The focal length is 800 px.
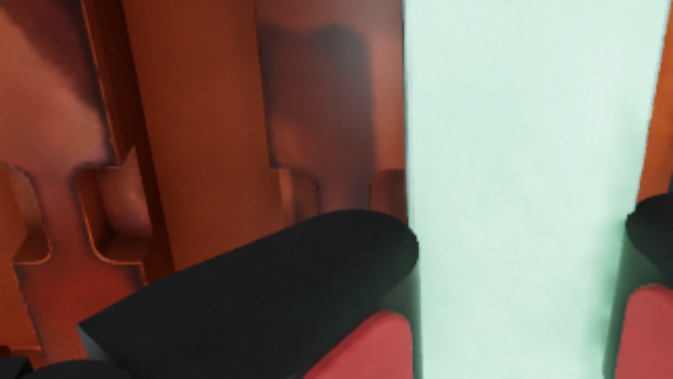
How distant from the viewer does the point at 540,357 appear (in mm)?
164

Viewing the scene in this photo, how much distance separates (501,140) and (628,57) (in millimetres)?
25

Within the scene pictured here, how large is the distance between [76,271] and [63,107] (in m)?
0.057

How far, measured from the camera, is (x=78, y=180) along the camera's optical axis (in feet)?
0.783

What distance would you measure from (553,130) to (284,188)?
129 mm

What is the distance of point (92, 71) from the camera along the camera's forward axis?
219 millimetres

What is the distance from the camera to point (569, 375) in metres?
0.167

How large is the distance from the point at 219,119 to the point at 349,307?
0.138 m

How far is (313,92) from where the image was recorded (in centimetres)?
21.7

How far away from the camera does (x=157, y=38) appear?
0.795 ft

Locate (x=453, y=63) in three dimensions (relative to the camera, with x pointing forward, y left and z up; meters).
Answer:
(0.128, -0.019, 0.020)

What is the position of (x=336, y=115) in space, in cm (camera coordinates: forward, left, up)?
(22.1, 0.0, 2.0)

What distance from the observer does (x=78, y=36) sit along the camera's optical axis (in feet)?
0.702

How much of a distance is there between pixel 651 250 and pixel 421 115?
0.047 metres

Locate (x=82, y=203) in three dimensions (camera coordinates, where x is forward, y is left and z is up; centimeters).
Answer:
(24.3, 7.3, -0.4)

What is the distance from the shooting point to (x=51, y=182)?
23.9 cm

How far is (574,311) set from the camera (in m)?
0.157
